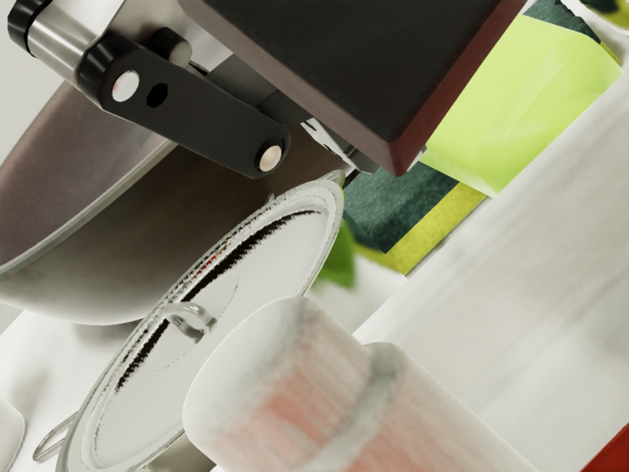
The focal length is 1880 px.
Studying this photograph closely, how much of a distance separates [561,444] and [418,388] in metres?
0.066

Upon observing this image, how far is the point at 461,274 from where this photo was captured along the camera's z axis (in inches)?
15.44

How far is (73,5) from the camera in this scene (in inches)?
12.35

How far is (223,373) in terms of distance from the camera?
0.992 feet

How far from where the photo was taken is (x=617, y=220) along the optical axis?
0.388 m

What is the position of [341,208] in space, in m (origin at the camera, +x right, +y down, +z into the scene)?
(0.007, -0.007, 0.450)

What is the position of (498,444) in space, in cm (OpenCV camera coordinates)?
(3.0, 3.4, 31.0)

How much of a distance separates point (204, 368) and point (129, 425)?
0.147 meters

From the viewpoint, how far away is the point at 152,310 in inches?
20.30

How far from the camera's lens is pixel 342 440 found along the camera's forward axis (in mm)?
293

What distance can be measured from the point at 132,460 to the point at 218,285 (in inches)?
2.29

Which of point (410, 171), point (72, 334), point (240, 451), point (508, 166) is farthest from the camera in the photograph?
point (72, 334)

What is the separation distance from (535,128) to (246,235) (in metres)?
0.103

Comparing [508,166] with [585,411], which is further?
[508,166]

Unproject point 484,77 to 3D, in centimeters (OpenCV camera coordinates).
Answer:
(4.1, -3.8, 45.1)

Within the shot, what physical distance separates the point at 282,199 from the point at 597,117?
129 mm

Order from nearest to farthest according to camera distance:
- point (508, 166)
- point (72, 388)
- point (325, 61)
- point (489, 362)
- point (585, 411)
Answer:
1. point (325, 61)
2. point (585, 411)
3. point (489, 362)
4. point (508, 166)
5. point (72, 388)

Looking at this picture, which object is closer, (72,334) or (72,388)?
(72,388)

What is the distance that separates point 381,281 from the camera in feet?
1.483

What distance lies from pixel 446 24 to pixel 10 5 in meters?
1.008

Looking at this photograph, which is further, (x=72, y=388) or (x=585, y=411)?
(x=72, y=388)

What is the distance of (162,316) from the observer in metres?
0.511

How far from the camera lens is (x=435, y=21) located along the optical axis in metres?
0.205
